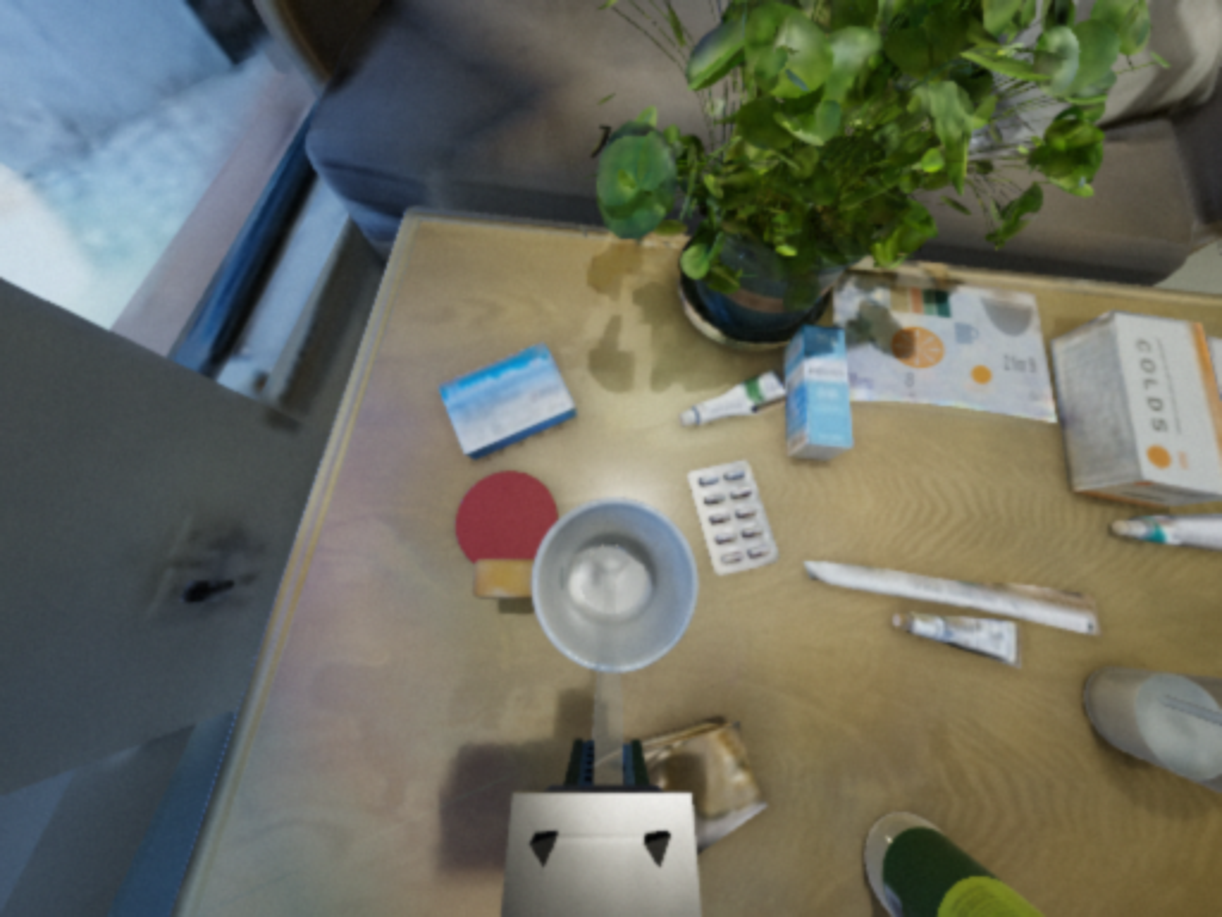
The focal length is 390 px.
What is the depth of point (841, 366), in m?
0.343
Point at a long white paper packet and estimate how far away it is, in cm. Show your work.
Pixel: (1046, 602)
Edges: (810, 561), (1097, 616)
Apparent span = √((1097 - 810)² + (616 - 561)²) = 292 px
Actual span ≈ 23.6 cm
Distance from the camera = focal length × actual span / apparent span = 390 × 23.6 / 292 = 31.5 cm
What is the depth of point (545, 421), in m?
0.346
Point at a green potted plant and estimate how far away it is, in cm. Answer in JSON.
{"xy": [772, 256], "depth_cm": 28.4}
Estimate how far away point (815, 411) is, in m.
0.330
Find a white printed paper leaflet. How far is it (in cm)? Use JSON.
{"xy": [974, 349], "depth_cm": 39.4}
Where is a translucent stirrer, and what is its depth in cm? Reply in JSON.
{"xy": [609, 564], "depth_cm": 27.7}
